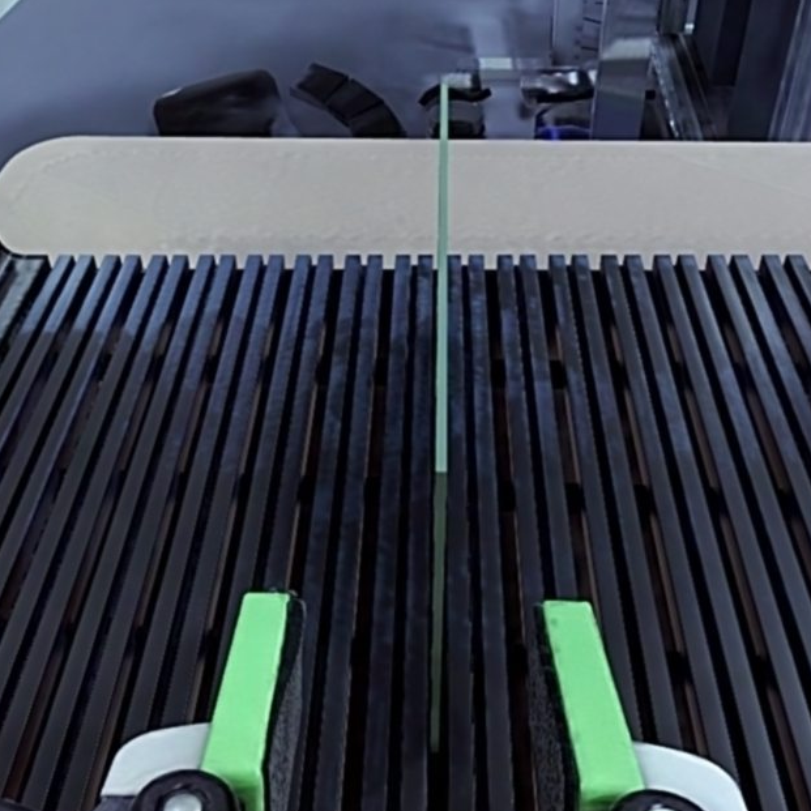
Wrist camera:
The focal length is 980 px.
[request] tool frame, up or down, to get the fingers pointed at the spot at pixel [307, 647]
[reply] down
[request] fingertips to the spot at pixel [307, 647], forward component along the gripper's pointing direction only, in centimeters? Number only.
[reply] 4
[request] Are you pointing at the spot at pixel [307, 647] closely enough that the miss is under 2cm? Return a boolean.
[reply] False
